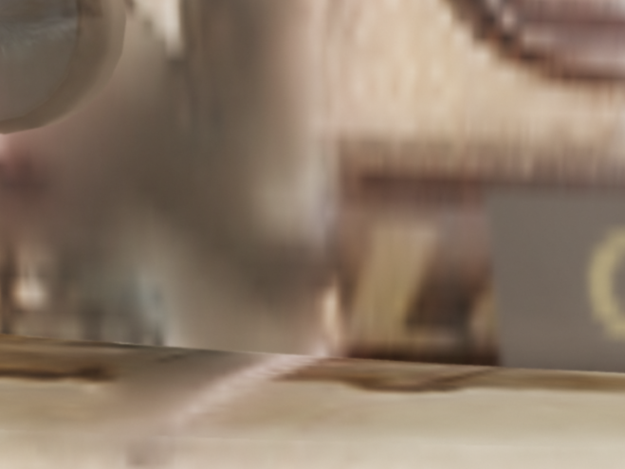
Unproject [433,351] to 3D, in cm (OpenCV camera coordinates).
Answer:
(1.0, 1.0, 8.5)

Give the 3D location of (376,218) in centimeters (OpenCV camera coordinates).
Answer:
(0.5, -0.1, 8.4)

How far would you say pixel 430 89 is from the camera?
0.274 feet

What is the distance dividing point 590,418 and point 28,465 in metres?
0.036

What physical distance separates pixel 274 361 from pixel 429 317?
16mm

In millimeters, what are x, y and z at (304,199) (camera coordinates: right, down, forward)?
(-1, -3, 84)

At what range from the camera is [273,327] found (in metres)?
0.085

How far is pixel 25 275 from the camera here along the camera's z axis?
0.273 ft

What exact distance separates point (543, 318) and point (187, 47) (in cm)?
3.7

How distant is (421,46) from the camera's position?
8.3 cm

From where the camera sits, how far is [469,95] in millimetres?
84

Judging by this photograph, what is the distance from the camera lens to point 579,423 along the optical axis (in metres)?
0.066

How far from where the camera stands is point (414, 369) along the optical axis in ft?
0.248

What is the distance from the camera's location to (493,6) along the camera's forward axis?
83 mm

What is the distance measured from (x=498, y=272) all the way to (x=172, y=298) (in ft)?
0.090

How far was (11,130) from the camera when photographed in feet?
0.252
